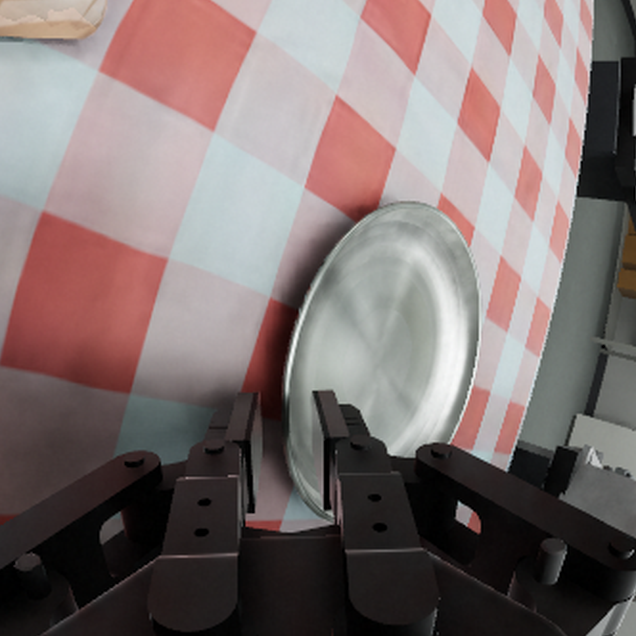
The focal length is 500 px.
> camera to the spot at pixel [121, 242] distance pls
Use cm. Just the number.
12.8
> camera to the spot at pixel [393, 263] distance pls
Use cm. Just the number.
21.2
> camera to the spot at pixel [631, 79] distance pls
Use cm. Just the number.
50.5
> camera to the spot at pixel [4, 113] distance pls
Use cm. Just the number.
9.9
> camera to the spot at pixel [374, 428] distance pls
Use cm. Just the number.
22.2
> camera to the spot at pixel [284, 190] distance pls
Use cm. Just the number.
16.7
